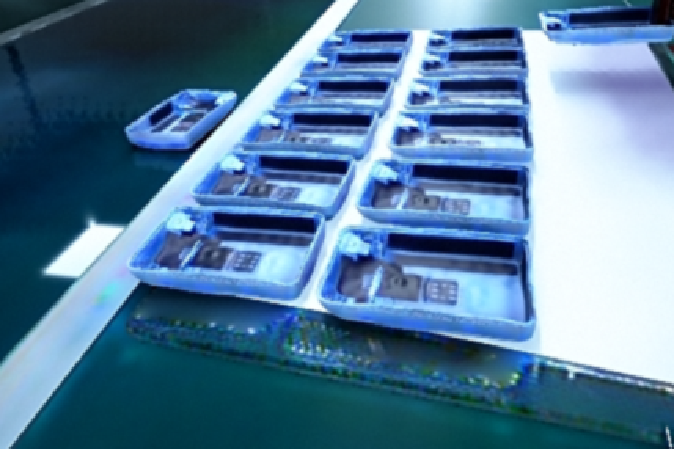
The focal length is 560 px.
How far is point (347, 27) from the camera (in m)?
0.77
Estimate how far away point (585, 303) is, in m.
0.27
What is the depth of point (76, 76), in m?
0.70
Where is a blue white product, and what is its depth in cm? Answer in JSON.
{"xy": [421, 291], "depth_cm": 28.4}
